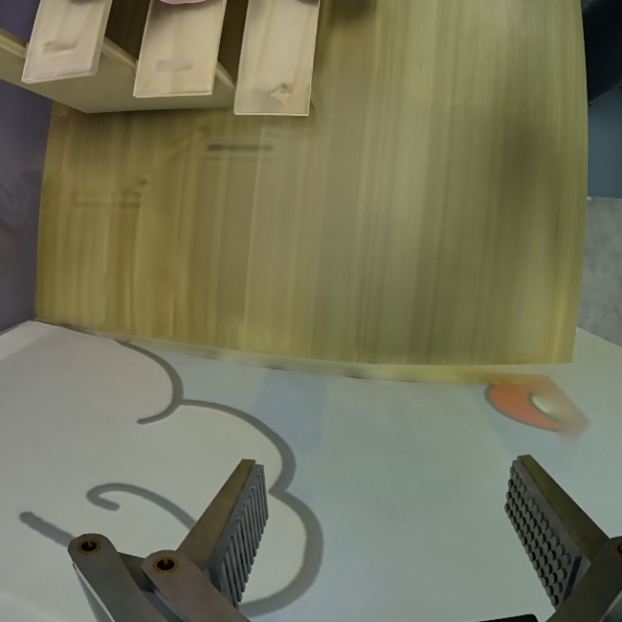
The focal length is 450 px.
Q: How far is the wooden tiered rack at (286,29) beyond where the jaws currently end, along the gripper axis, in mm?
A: 215 millimetres
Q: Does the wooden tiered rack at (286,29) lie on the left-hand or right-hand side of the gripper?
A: Left
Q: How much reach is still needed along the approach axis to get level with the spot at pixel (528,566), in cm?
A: 4.4 centimetres
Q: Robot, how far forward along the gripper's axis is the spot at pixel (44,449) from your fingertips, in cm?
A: 8.2 centimetres
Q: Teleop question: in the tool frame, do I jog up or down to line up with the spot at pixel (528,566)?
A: Down
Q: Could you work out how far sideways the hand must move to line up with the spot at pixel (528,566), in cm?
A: Right 8.4 centimetres
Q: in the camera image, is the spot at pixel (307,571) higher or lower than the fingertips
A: Lower
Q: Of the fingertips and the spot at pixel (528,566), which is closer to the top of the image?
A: The fingertips
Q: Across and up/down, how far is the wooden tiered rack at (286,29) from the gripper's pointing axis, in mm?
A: Left 74 millimetres / up 263 millimetres
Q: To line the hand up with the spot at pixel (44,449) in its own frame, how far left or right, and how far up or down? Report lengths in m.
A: Left 0.225 metres / down 0.057 metres
